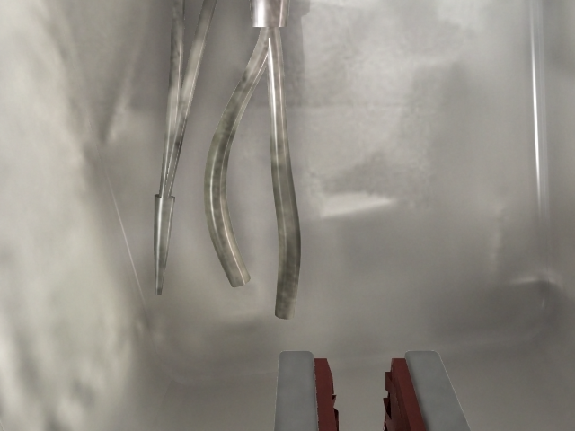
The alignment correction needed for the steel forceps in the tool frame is 2.0 cm to the left and 4.8 cm up.
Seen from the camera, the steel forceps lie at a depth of 18.7 cm.
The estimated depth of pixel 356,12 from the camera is 19.9 cm.
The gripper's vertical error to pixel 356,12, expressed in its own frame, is 4.6 cm up.
